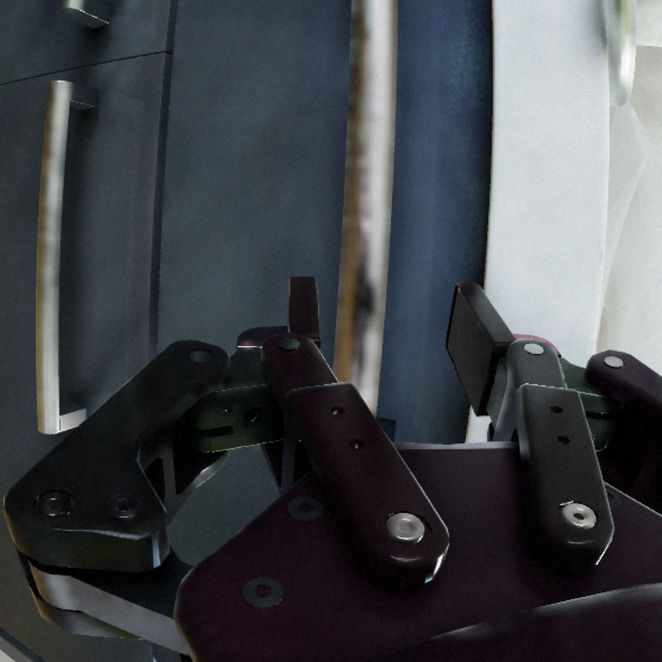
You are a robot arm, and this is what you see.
The depth of the point at column 304, row 310 is 14.4 centimeters.
The depth of the point at column 370, row 608 is 7.0 centimeters.
Of the point at column 471, row 467 and the point at column 419, row 58, the more remote from the camera is the point at column 419, row 58.
Measured from the camera, the farther of the point at column 159, row 440 and the point at column 89, row 608 is the point at column 159, row 440.
The camera is separated from the point at column 458, row 580 by 7.5 centimeters.
The point at column 458, row 580 and the point at column 471, row 467 are 2.5 centimeters apart.
